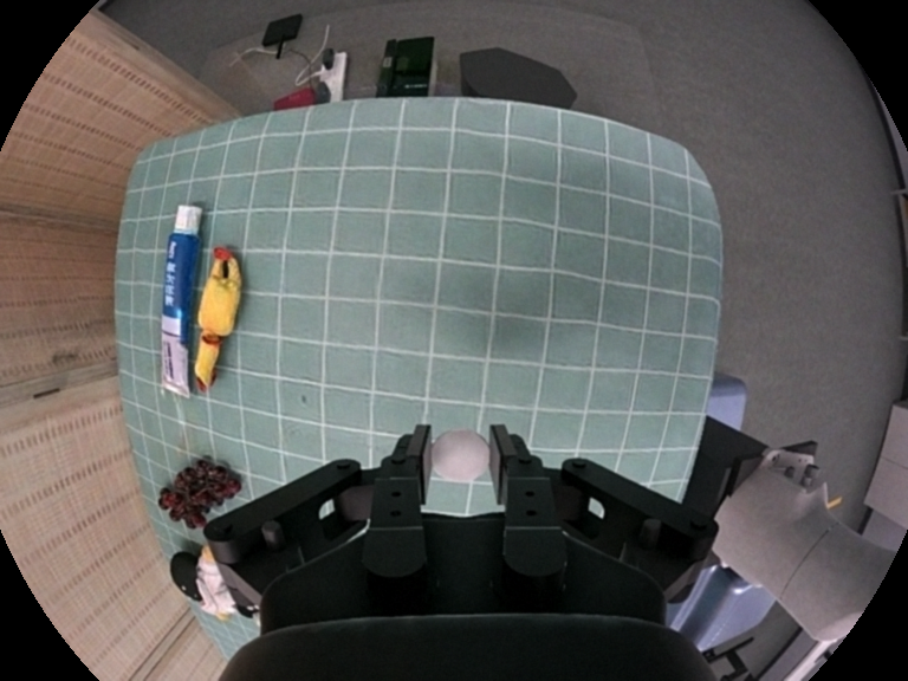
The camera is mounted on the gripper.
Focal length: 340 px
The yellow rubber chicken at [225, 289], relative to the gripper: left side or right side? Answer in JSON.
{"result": "left"}
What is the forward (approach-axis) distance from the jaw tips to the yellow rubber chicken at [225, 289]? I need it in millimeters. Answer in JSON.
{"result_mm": 111}
